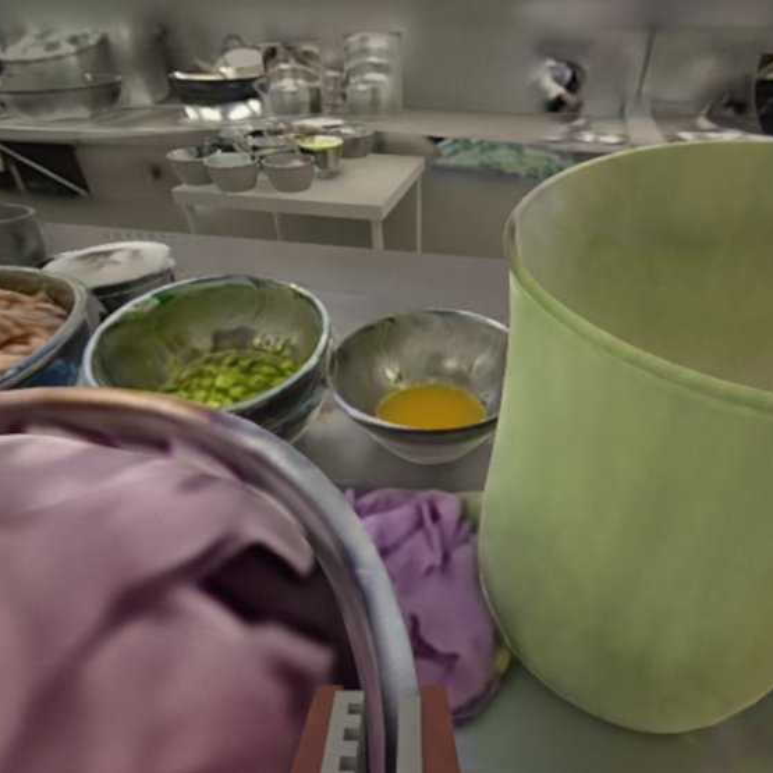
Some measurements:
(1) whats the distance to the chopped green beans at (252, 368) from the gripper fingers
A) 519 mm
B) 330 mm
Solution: B) 330 mm
